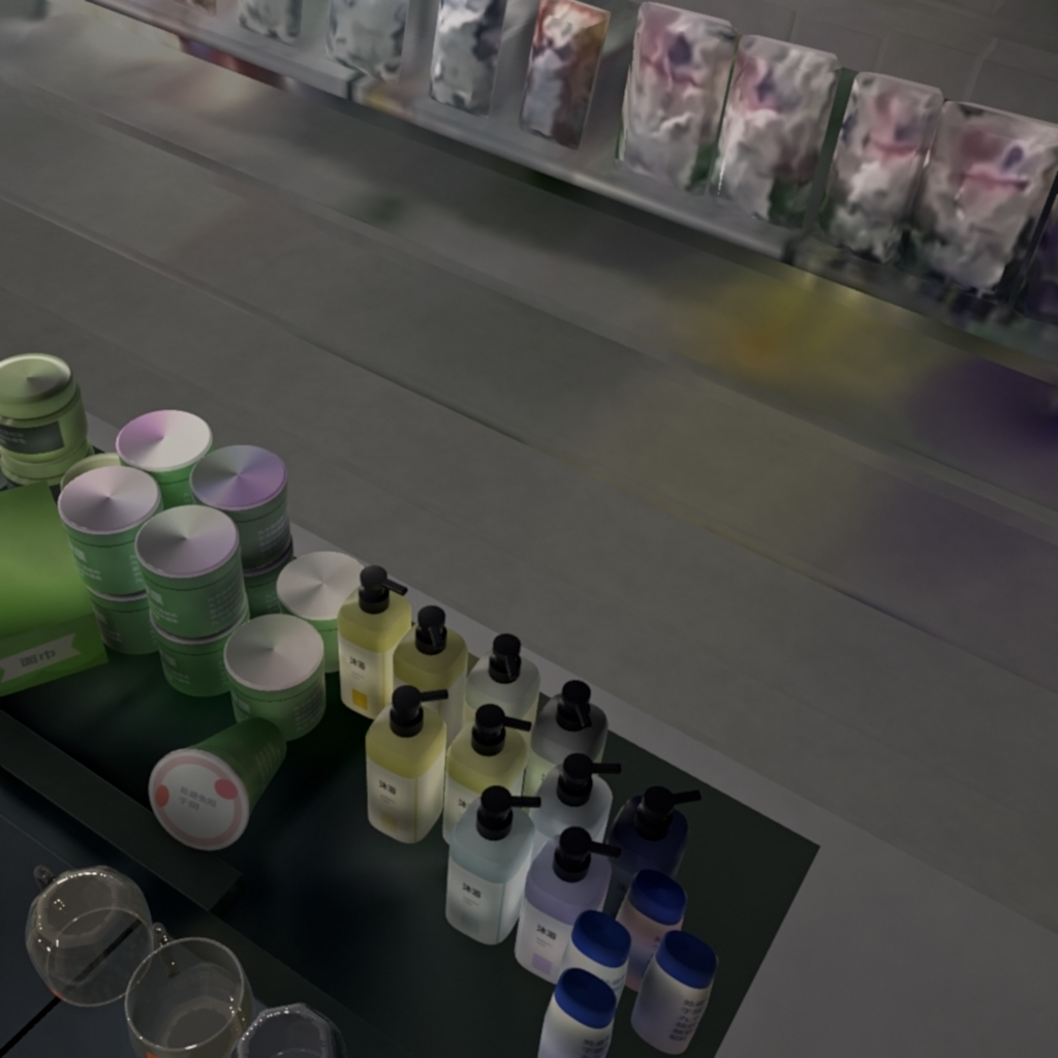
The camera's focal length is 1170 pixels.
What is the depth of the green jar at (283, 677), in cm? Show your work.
Real size ≈ 9.2 cm
Opposite edges: (228, 679), (324, 676)
Size in the image = √((324 - 228)² + (679 - 676)²) = 96 px
Depth = focal length × real size / size in the image = 1170 × 9.2 / 96 = 112.1 cm
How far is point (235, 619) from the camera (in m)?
1.147
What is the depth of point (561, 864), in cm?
91.9
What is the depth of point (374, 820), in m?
1.098
